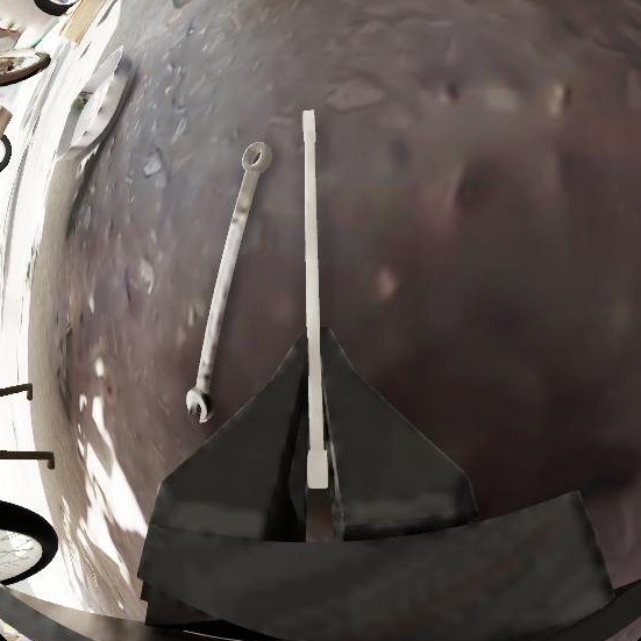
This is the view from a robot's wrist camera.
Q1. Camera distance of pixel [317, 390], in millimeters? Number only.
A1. 104

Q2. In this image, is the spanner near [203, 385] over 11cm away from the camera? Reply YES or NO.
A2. YES

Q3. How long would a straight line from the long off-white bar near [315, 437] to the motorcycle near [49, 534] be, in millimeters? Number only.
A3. 896

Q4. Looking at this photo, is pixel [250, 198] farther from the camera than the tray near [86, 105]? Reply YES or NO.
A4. NO

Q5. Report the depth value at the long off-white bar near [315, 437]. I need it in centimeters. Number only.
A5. 10

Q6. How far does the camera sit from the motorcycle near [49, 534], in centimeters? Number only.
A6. 49

